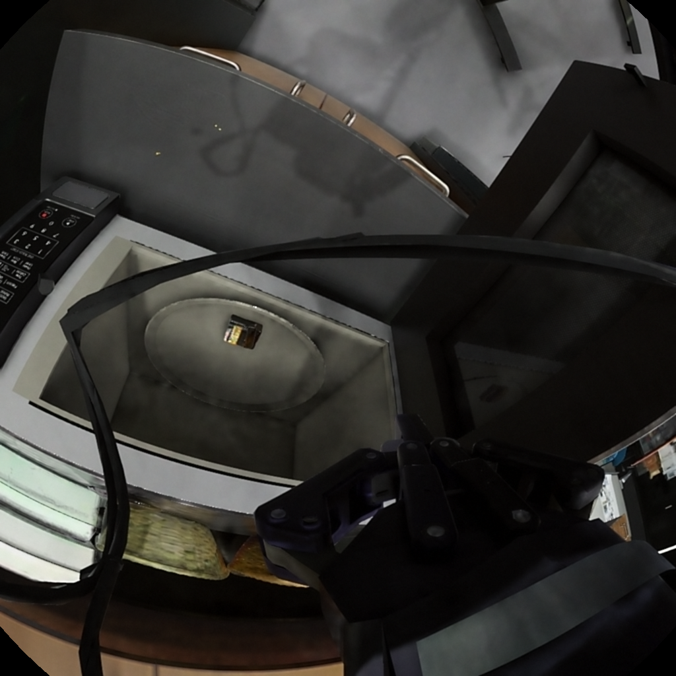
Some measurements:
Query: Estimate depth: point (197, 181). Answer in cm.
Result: Roughly 30.5 cm
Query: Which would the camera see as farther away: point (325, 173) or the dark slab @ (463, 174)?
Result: The dark slab @ (463, 174)
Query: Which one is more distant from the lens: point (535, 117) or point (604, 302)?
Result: Point (535, 117)
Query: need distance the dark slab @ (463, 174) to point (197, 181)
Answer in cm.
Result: Roughly 60.3 cm
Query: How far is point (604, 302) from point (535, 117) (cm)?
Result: Roughly 121.7 cm
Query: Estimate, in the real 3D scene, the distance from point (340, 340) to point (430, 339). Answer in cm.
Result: Roughly 13.0 cm
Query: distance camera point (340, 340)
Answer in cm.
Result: Roughly 42.9 cm
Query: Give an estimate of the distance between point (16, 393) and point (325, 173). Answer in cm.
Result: Roughly 37.2 cm
